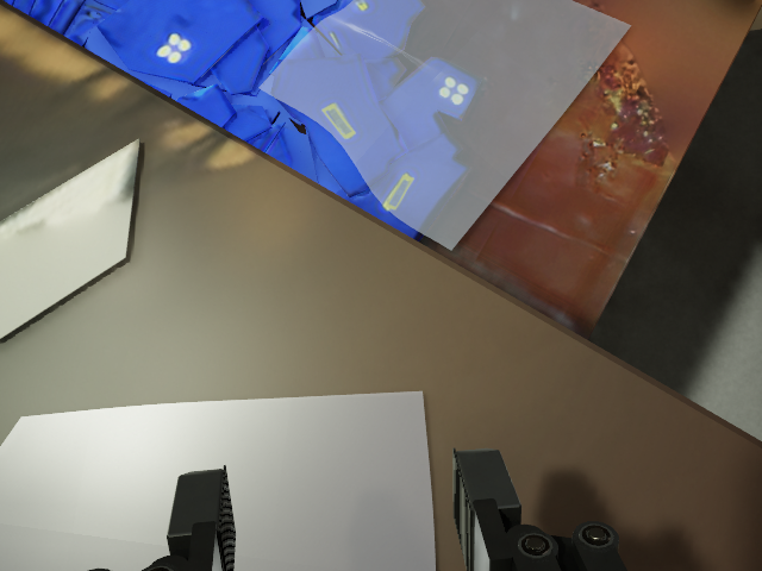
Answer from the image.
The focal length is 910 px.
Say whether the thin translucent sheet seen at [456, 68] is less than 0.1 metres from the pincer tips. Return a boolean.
False
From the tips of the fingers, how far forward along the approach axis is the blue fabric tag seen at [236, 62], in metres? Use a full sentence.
The remaining forward travel before the fingers are even with the blue fabric tag seen at [236, 62] is 0.32 metres.
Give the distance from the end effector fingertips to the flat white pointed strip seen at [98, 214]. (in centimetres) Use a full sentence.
The straight-line distance between the gripper tips and the flat white pointed strip seen at [98, 214] is 12 centimetres.
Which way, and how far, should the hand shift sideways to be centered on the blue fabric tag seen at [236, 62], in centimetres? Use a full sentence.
The left/right displacement of the blue fabric tag seen at [236, 62] relative to the tool tip is 3 centimetres to the left.
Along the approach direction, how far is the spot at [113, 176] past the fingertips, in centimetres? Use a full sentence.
Depth-wise, along the approach, the spot at [113, 176] lies in front of the fingers by 11 centimetres.
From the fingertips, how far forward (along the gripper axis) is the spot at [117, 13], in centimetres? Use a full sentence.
The approach depth from the fingertips to the spot at [117, 13] is about 34 centimetres.
